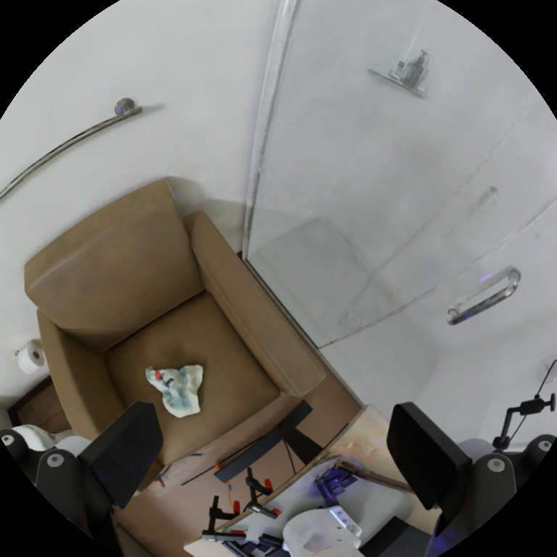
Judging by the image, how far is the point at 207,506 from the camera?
730 millimetres

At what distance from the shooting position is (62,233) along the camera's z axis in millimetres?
430

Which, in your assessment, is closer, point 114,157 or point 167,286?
point 114,157

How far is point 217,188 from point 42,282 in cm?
71.3

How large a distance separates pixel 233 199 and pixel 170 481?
5.130ft

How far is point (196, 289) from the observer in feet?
2.719

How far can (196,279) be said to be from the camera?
0.786 metres

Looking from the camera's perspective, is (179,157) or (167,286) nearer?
(179,157)

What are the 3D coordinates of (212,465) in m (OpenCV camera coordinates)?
(-0.367, 1.036, 0.871)

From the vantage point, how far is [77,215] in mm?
438

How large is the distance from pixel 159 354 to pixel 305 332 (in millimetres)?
847

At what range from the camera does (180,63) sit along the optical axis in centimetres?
31.2

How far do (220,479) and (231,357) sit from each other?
75.4 centimetres

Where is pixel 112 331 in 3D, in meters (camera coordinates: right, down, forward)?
(-0.609, 0.196, 0.636)

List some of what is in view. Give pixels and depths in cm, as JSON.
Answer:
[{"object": "towel", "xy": [180, 395], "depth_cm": 58.7}]

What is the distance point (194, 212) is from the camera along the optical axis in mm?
710

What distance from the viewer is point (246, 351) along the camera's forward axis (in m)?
0.783

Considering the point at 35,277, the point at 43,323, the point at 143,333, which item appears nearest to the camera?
the point at 35,277
